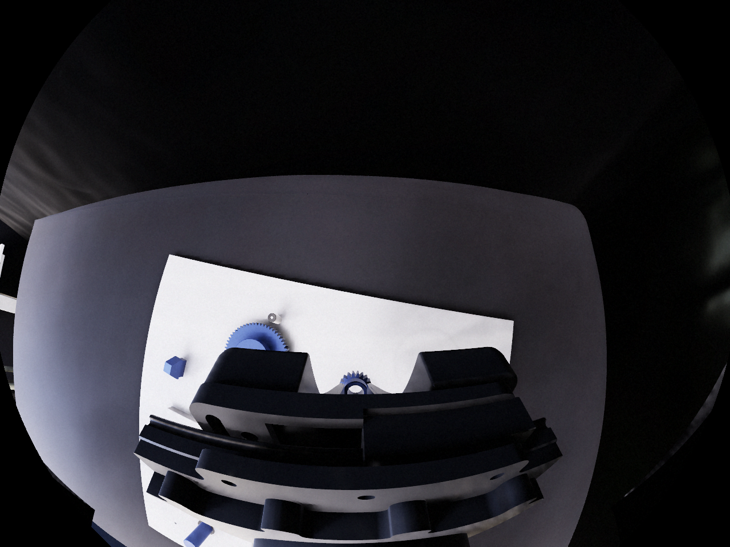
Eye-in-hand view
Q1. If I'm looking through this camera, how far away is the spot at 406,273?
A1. 0.248 m, roughly.

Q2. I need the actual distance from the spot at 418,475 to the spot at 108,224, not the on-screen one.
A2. Estimated: 0.469 m.

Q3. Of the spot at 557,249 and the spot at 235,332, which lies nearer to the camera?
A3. The spot at 235,332 is closer to the camera.

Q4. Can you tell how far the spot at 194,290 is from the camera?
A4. 0.225 m, roughly.

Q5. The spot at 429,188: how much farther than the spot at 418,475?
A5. Roughly 0.251 m.

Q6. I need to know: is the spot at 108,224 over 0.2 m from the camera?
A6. Yes

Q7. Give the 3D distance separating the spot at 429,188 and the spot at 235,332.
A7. 0.252 m or so.

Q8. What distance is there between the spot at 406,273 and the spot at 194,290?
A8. Around 0.219 m, point to point.

